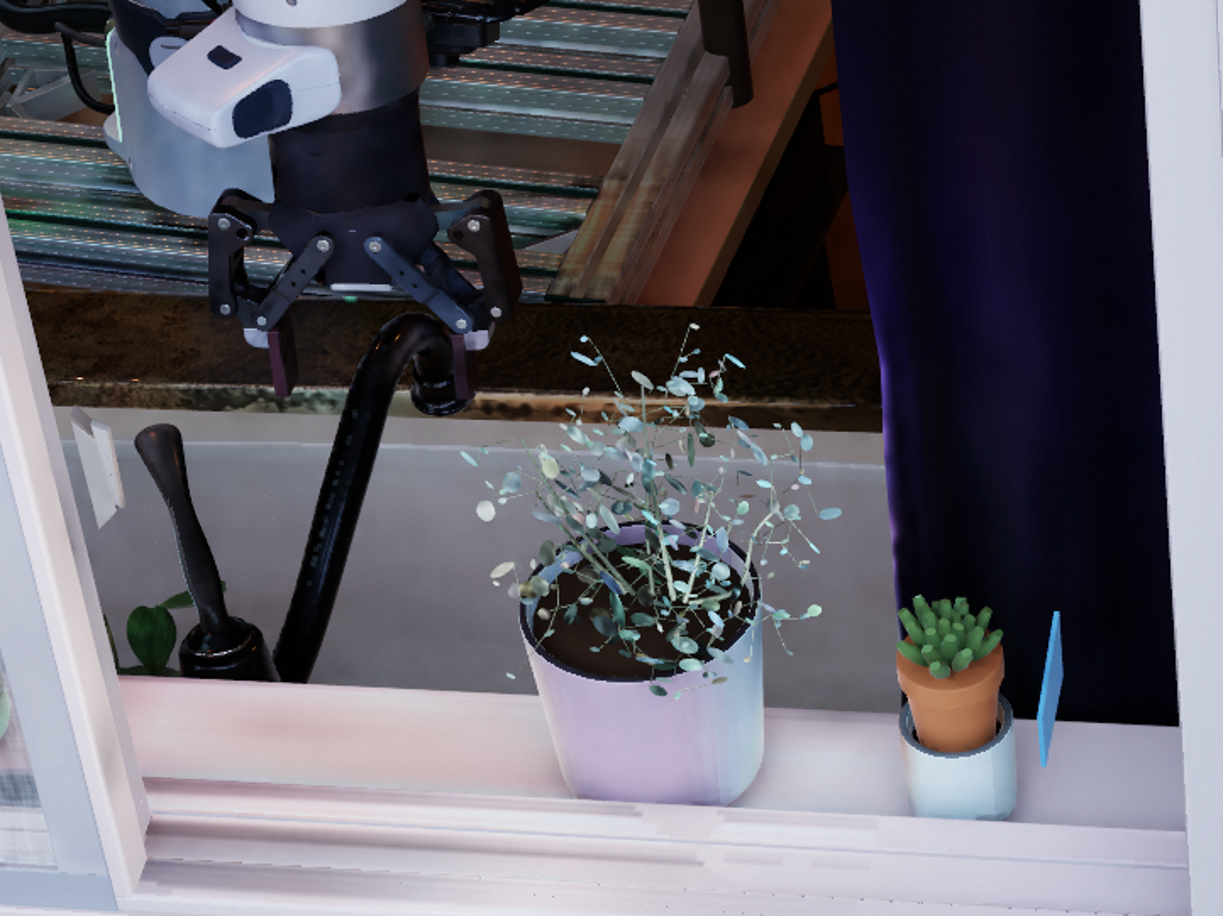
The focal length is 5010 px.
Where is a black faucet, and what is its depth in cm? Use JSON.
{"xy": [244, 654], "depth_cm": 232.4}
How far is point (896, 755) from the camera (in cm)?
214.5
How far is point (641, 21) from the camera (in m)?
3.136
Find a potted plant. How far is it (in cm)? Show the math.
Location: (625, 676)
Edges: (520, 628), (757, 569)
Apparent size = √((757 − 520)² + (628 − 569)²) = 244 px
Actual size ≈ 10.3 cm
Depth = focal length × actual size ÷ apparent size = 5010 × 10.3 ÷ 244 = 211.5 cm
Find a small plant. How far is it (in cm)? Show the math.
Location: (937, 737)
Edges: (901, 711), (1009, 705)
Apparent size = √((1009 − 901)² + (711 − 705)²) = 108 px
Actual size ≈ 4.5 cm
Depth = focal length × actual size ÷ apparent size = 5010 × 4.5 ÷ 108 = 208.8 cm
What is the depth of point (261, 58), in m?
2.326
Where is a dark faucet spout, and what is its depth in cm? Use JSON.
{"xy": [429, 353], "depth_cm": 246.4}
